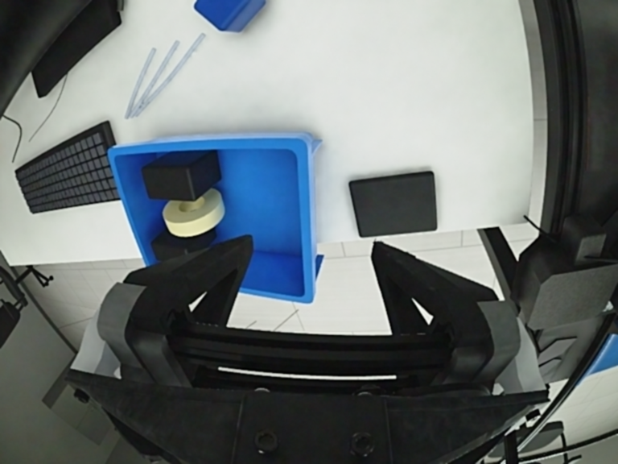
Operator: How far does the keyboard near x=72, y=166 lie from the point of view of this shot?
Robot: 371 millimeters or so.
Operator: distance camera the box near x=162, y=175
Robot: Looks like 276 millimeters.
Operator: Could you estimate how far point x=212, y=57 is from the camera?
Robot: Estimated at 260 millimeters.
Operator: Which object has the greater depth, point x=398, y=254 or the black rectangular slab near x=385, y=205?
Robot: It's the black rectangular slab near x=385, y=205.
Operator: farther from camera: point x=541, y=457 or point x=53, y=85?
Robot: That's point x=541, y=457.
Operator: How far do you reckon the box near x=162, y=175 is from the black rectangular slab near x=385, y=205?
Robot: Looks like 236 millimeters.
